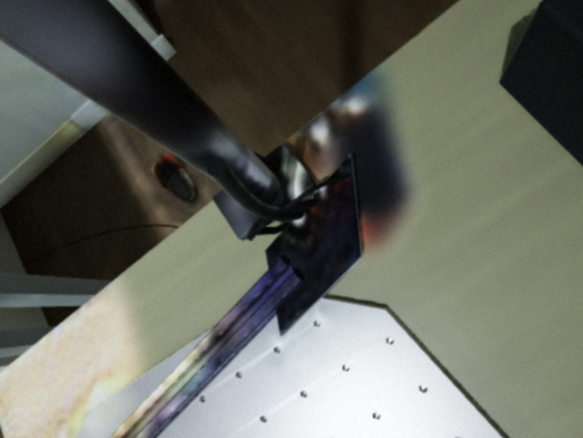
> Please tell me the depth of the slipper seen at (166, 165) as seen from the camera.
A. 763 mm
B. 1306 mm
B.
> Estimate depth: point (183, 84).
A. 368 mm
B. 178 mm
B.
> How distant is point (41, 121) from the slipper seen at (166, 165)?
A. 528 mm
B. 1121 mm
A.
